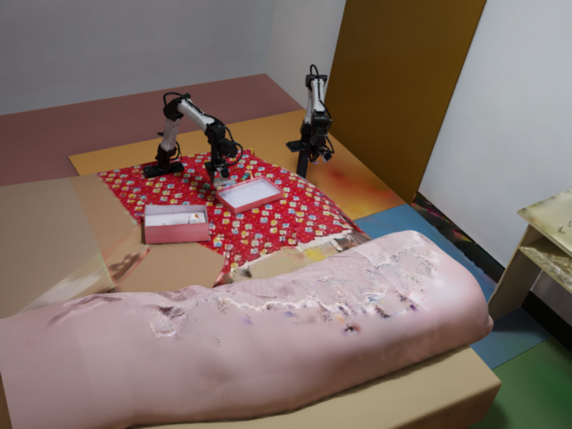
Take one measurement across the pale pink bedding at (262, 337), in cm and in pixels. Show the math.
Actual size ≈ 174.2 cm
Edge pixels: (4, 390), (483, 292)
Apparent size = √((483 - 4)² + (390 - 292)²) = 489 px
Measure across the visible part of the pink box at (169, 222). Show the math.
Actual size ≈ 28.3 cm
Edge pixels: (144, 224), (208, 221)
Apparent size = √((208 - 144)² + (224 - 221)²) = 64 px
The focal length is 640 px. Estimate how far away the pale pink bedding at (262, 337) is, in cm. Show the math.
Depth = focal length · actual size / apparent size = 640 · 174.2 / 489 = 228.0 cm
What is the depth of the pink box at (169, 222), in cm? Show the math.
Depth = focal length · actual size / apparent size = 640 · 28.3 / 64 = 283.0 cm
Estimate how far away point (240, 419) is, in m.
2.160
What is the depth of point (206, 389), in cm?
212.3
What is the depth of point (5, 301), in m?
2.449
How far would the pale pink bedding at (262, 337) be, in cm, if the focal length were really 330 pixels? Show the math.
Depth = focal length · actual size / apparent size = 330 · 174.2 / 489 = 117.6 cm
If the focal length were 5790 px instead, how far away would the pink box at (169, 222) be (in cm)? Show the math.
Depth = focal length · actual size / apparent size = 5790 · 28.3 / 64 = 2560.3 cm
